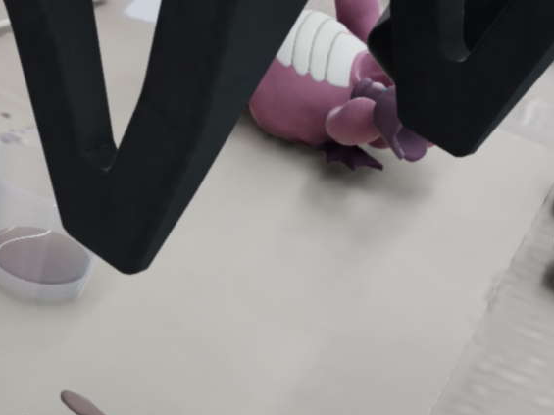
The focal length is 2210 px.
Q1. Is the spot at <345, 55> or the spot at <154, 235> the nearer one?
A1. the spot at <154, 235>

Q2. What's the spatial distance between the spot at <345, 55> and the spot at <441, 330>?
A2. 102 mm

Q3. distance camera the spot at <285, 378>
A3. 556 mm

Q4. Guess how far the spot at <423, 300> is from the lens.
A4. 607 mm

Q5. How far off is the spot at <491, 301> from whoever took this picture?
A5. 623 mm

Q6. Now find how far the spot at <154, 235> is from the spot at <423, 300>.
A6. 321 mm

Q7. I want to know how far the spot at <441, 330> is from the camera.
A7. 596 mm

